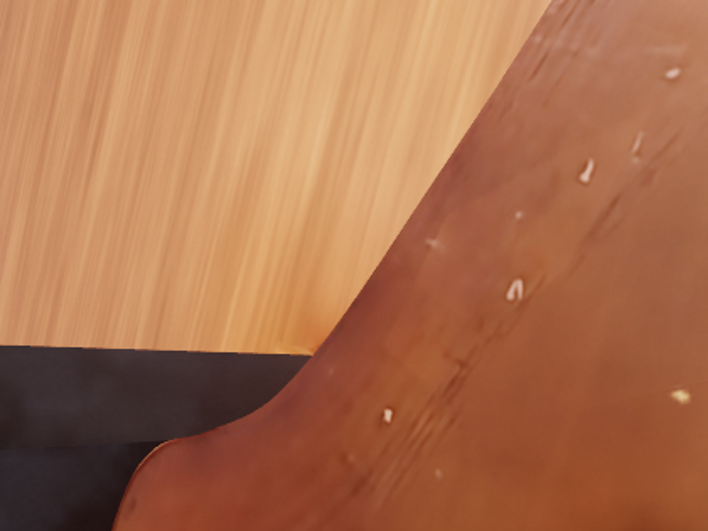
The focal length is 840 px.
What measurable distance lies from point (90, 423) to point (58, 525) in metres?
0.064

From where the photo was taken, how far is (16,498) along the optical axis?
0.492 m

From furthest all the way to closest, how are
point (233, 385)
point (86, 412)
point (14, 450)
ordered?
point (233, 385)
point (86, 412)
point (14, 450)

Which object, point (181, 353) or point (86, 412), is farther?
point (181, 353)

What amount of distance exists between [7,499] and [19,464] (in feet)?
0.081

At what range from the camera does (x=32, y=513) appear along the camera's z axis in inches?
19.86

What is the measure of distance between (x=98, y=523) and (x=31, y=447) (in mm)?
86

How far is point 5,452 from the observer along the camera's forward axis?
0.473m

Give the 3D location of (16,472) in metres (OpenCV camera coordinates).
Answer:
(-0.190, 0.117, 0.483)

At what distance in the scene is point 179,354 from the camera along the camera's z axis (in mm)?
658

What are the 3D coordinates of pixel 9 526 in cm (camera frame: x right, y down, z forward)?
(-20.0, 15.2, 49.9)

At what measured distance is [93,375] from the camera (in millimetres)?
581

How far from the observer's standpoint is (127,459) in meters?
0.529

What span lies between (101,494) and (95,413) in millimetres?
50

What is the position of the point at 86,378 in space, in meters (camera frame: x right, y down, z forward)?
(-0.178, 0.076, 0.574)

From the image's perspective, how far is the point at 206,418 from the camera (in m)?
0.585

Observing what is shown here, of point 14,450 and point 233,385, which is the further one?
point 233,385

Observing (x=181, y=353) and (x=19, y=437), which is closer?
(x=19, y=437)

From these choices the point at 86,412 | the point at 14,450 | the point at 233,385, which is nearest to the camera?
the point at 14,450

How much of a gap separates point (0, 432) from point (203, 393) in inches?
6.25

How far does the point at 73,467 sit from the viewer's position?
0.506m

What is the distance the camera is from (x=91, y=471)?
20.32 inches

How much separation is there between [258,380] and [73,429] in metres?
0.183
